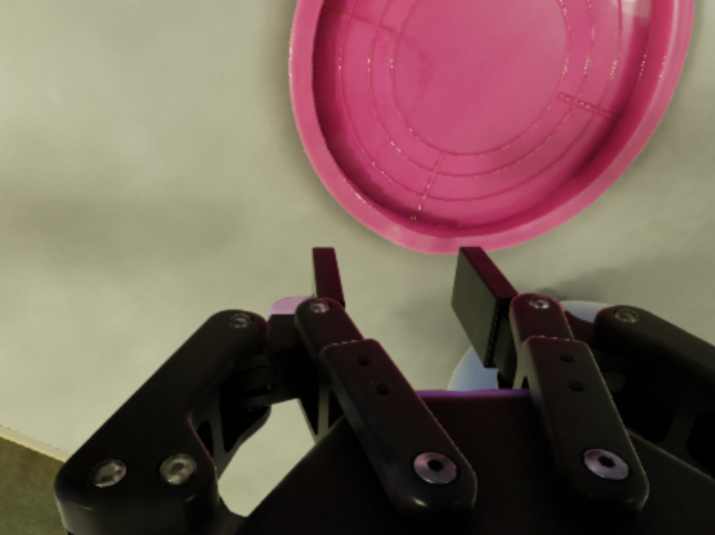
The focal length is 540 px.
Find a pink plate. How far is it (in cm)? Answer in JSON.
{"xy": [474, 77], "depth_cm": 24.8}
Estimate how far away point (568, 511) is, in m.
0.078
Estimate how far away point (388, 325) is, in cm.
31.3
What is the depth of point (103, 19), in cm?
22.4
